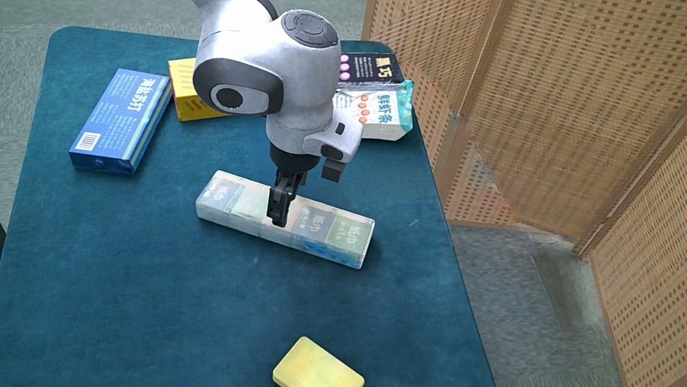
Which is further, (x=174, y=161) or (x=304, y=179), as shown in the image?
(x=174, y=161)

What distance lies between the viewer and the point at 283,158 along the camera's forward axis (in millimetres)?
841

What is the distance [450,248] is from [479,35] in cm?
60.2

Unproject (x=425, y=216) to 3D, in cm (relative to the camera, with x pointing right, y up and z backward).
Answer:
(14.4, -4.1, -106.8)

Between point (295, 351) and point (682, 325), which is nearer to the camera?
point (295, 351)

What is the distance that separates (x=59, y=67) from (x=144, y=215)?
41.3 centimetres

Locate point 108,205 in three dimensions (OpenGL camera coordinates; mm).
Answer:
(-388, -19, -1006)

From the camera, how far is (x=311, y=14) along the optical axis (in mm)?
728

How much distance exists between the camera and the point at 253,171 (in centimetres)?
108.8

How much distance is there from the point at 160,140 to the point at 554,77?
0.904 meters

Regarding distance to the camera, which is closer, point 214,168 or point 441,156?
point 214,168

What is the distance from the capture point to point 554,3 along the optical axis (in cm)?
129.4

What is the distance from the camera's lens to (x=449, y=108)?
63.08 inches

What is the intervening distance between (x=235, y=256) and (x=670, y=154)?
3.740 feet

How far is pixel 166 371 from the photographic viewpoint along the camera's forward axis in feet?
2.766

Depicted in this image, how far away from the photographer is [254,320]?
907 mm

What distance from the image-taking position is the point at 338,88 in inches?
46.41
